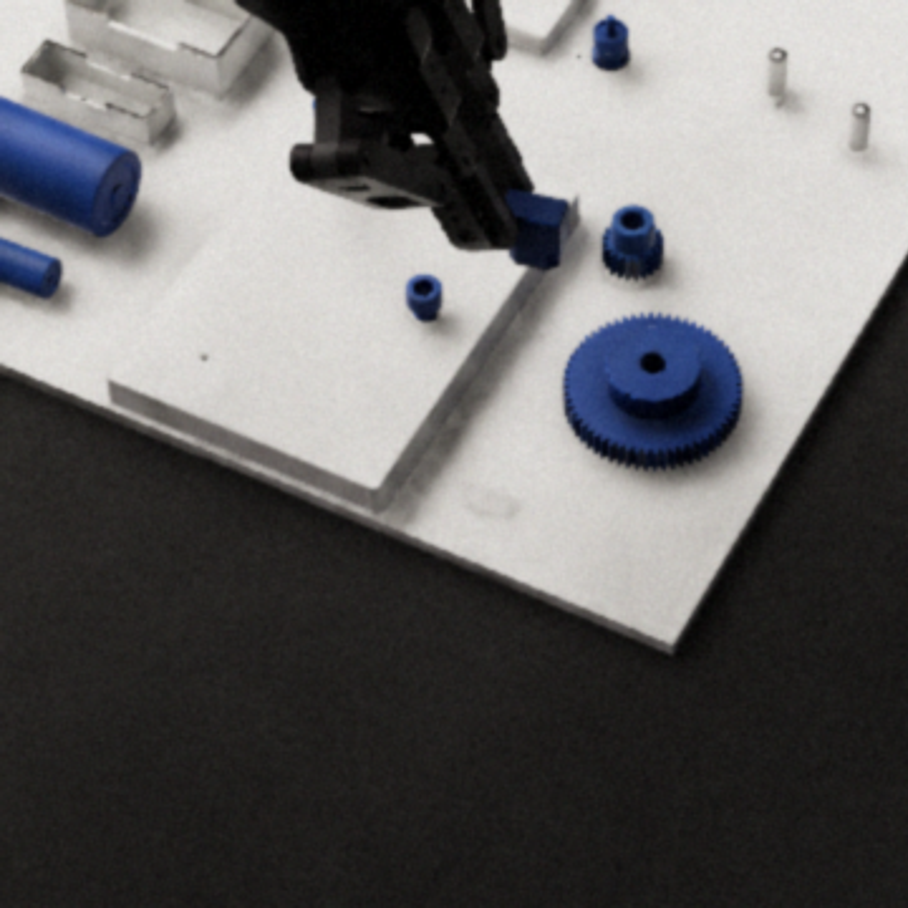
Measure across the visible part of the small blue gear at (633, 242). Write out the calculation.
True size ≈ 2.6 cm
Opposite edges: (633, 204), (633, 276)
Size in pixels = 276 − 204 = 72 px
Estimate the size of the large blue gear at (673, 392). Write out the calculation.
True size ≈ 6.1 cm
Opposite edges: (563, 392), (740, 392)
Size in pixels = 740 − 563 = 177 px
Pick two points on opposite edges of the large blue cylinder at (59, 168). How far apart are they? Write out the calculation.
True size ≈ 3.4 cm
Opposite edges: (41, 214), (77, 126)
Size in pixels = √((77 − 41)² + (214 − 126)²) = 95 px
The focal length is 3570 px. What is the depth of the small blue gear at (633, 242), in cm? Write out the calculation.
Depth = focal length × true size / size in pixels = 3570 × 2.6 / 72 = 128.9 cm
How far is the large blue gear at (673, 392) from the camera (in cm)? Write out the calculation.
Depth = focal length × true size / size in pixels = 3570 × 6.1 / 177 = 123.0 cm
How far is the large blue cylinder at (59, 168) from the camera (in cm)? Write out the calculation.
Depth = focal length × true size / size in pixels = 3570 × 3.4 / 95 = 127.8 cm
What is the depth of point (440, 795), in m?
1.149
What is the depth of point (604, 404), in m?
1.227
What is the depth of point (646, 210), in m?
1.267
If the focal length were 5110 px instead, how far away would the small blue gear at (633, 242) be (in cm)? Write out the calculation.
Depth = focal length × true size / size in pixels = 5110 × 2.6 / 72 = 184.5 cm
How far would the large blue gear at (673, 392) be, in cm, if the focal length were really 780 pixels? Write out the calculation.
Depth = focal length × true size / size in pixels = 780 × 6.1 / 177 = 26.9 cm
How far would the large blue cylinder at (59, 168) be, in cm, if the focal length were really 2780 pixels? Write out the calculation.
Depth = focal length × true size / size in pixels = 2780 × 3.4 / 95 = 99.5 cm
